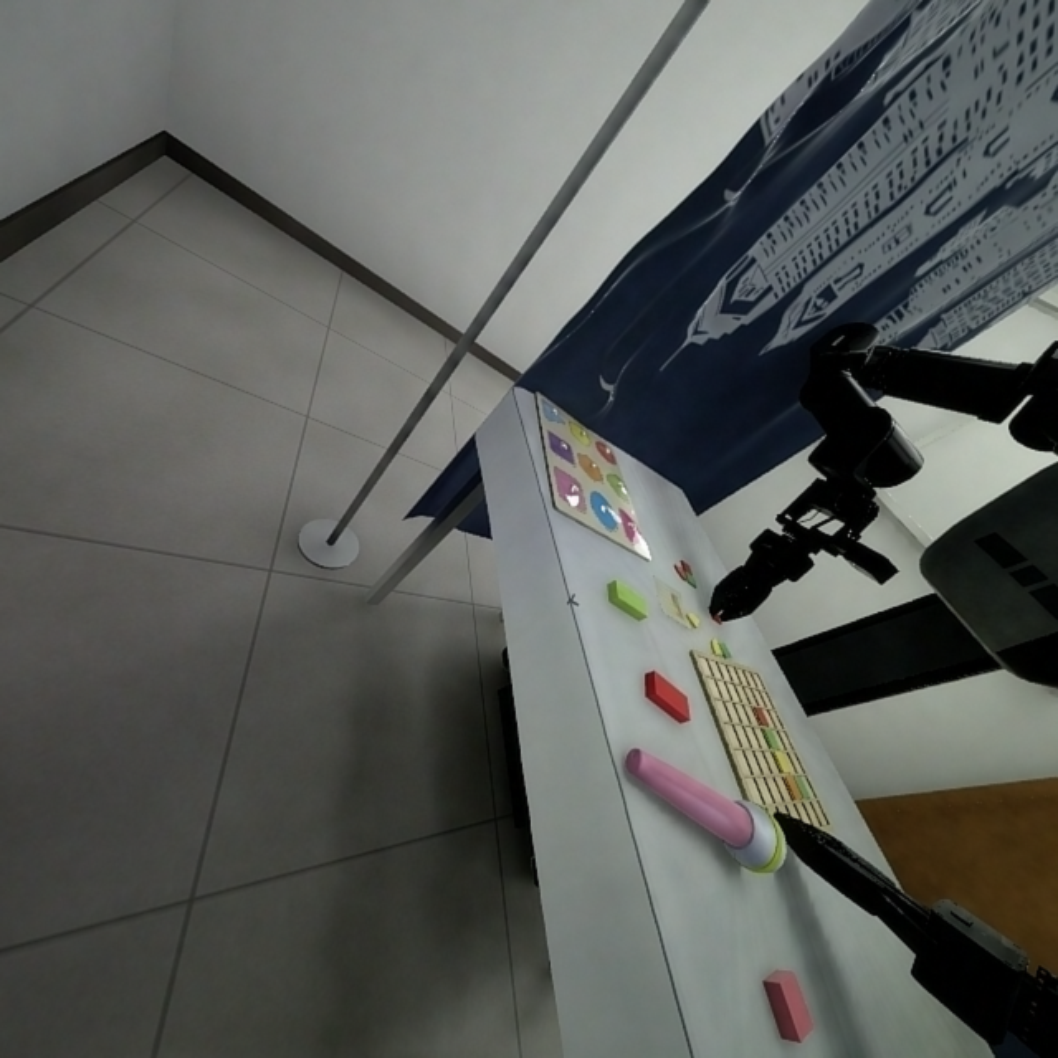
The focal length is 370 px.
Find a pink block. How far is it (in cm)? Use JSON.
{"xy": [786, 1005], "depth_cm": 28.7}
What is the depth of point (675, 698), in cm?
41.6
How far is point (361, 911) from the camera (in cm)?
70.8
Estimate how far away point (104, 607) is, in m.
0.705
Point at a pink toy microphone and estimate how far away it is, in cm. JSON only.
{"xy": [759, 848], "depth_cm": 32.8}
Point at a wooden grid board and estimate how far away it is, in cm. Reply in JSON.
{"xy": [748, 757], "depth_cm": 46.9}
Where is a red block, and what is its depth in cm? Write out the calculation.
Location: (678, 703)
Opposite edges: (644, 679), (690, 716)
Span in pixels = √((690 − 644)² + (716 − 679)²) = 59 px
Actual span ≈ 6.6 cm
Depth = focal length × actual span ÷ span in pixels = 370 × 6.6 ÷ 59 = 41.4 cm
